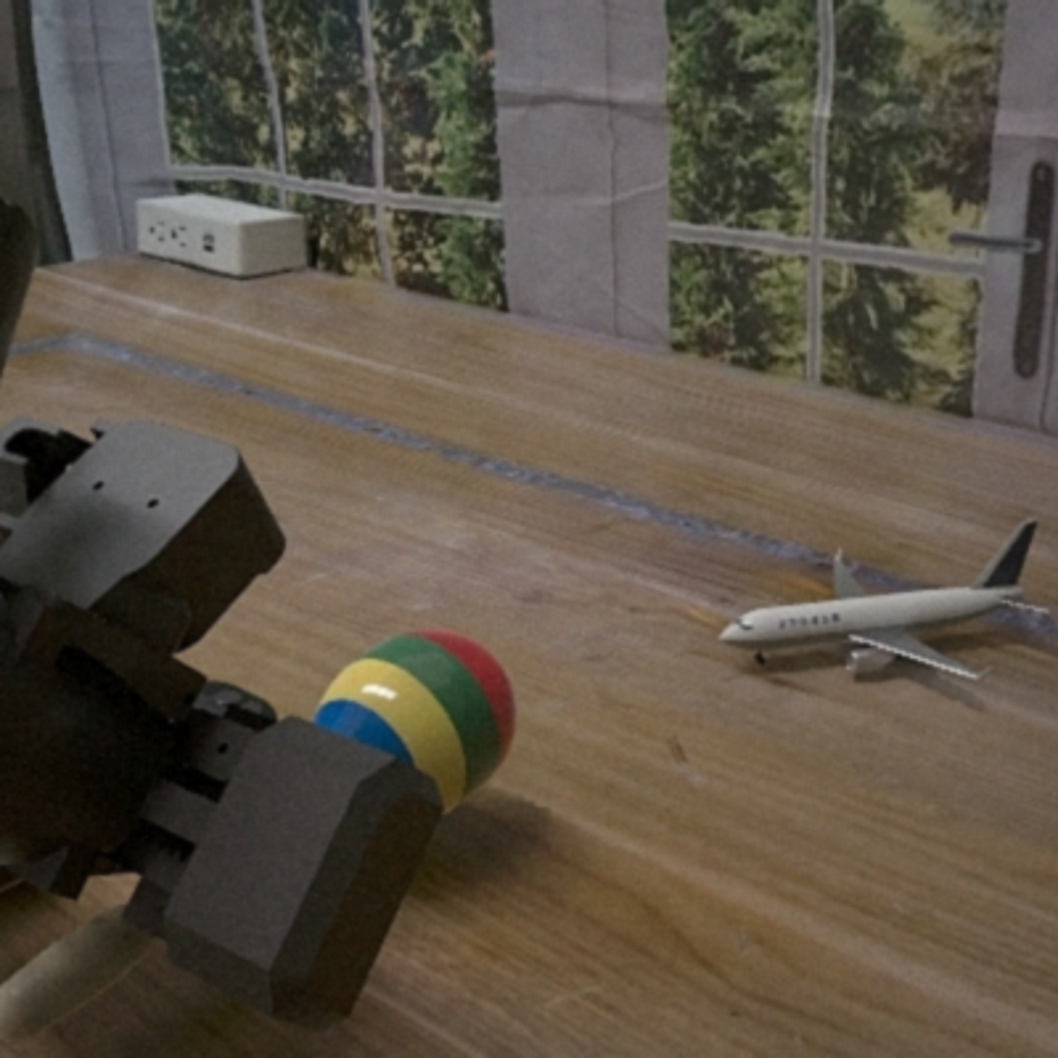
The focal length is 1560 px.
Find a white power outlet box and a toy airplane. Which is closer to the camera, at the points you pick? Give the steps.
White power outlet box: at (170, 231), depth ~ 130.5 cm
Toy airplane: at (860, 612), depth ~ 64.2 cm
Depths: 64.2 < 130.5
Closer to the camera: toy airplane
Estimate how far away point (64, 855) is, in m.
0.36
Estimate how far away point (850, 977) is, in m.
0.45
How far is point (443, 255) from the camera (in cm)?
121.9
